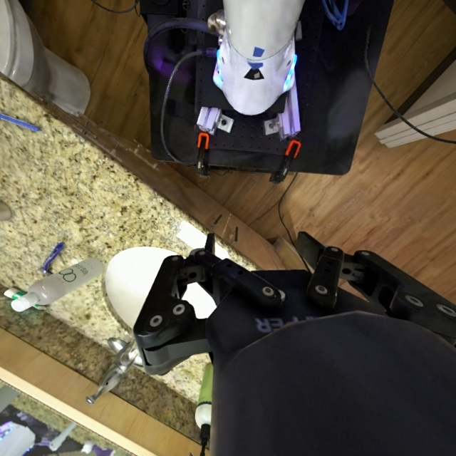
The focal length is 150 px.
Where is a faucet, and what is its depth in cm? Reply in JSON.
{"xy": [115, 373], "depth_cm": 43.1}
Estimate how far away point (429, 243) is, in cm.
117.3
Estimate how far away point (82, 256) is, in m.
0.44
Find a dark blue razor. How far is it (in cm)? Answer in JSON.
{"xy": [47, 263], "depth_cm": 42.9}
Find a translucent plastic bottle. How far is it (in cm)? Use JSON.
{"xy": [77, 278], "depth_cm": 37.1}
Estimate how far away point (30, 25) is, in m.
0.75
